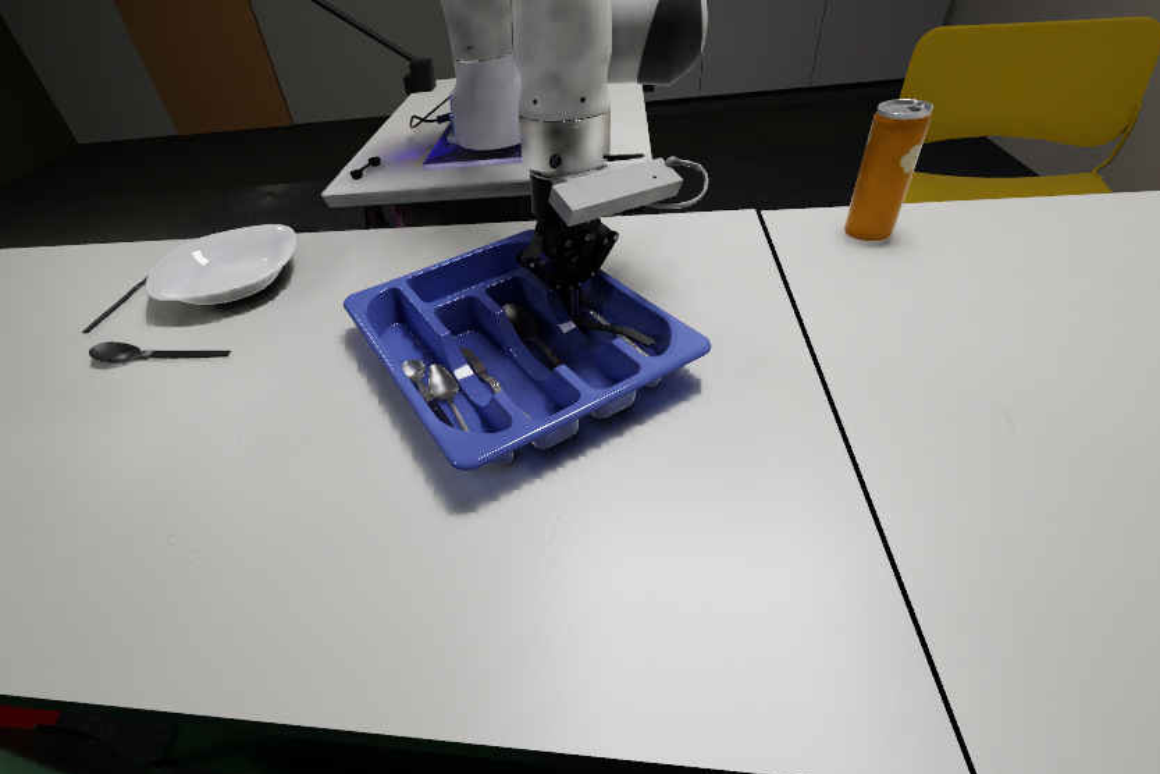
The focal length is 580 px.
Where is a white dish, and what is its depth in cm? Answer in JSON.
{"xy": [221, 256], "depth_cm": 91.7}
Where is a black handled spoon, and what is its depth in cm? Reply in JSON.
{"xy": [120, 350], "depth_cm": 75.9}
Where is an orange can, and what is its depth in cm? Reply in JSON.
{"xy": [888, 151], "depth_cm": 67.6}
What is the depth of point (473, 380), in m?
0.619
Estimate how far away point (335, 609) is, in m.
0.445
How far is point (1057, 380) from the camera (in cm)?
53.5
